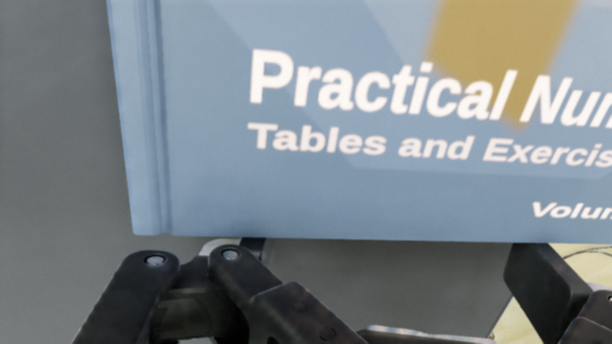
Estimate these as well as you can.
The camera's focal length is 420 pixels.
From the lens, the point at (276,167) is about 11.3 cm away.
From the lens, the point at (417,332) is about 9.6 cm away.
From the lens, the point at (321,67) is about 9.9 cm away.
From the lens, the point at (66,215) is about 16.4 cm away.
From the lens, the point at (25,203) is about 15.9 cm away.
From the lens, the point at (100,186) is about 15.9 cm away.
